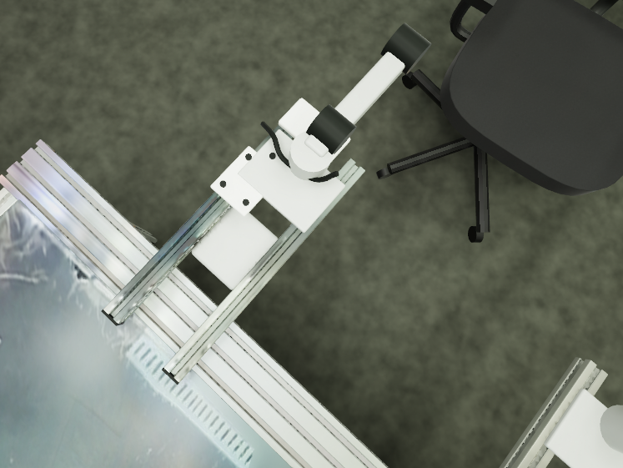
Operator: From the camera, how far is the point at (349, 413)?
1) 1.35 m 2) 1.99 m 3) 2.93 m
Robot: 1
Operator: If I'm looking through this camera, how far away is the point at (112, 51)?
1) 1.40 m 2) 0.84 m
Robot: 1
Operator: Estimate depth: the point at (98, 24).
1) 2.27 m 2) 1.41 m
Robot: 2
